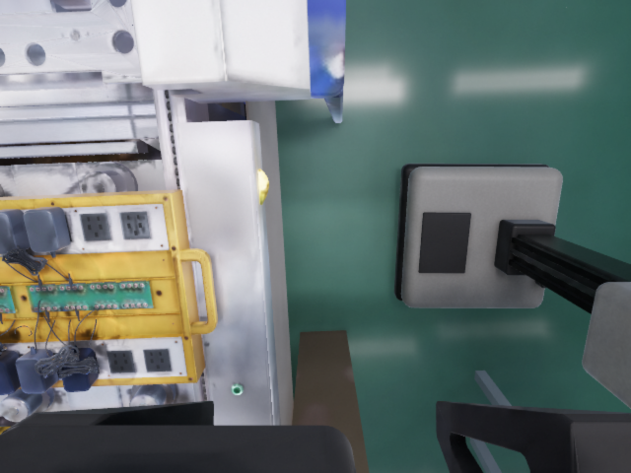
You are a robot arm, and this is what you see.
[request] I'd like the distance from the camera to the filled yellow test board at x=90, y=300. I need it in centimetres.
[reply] Roughly 54.6 cm
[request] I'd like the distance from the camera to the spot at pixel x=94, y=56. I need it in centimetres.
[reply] Roughly 53.9 cm
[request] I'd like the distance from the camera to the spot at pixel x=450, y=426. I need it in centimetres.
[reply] Roughly 13.0 cm
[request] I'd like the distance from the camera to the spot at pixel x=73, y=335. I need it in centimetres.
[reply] Roughly 56.7 cm
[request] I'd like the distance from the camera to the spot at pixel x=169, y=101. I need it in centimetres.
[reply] Roughly 52.6 cm
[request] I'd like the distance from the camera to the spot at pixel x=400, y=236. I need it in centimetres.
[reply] Roughly 124.3 cm
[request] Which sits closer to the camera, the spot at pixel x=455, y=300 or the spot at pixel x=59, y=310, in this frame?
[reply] The spot at pixel x=59, y=310
